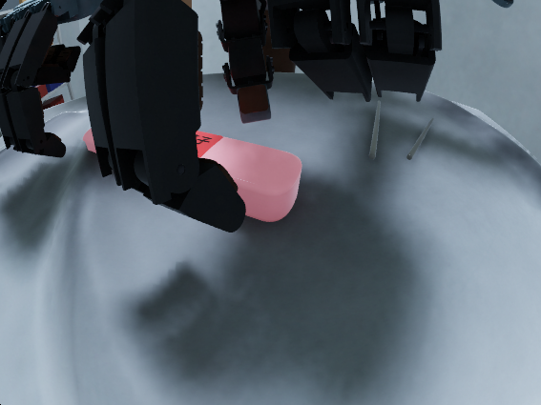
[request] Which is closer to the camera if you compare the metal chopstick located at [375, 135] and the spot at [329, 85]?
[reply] the spot at [329, 85]
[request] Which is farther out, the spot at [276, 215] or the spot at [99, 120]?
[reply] the spot at [276, 215]
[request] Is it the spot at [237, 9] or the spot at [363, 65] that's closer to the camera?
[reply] the spot at [363, 65]
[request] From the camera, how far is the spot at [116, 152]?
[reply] 2.1 inches
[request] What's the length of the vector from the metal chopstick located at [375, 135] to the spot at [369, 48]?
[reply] 6.8 inches
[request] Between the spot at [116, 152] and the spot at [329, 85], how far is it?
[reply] 3.2 inches
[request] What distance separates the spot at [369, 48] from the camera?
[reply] 2.2 inches
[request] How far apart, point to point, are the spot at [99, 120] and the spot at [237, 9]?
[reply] 5.3 inches
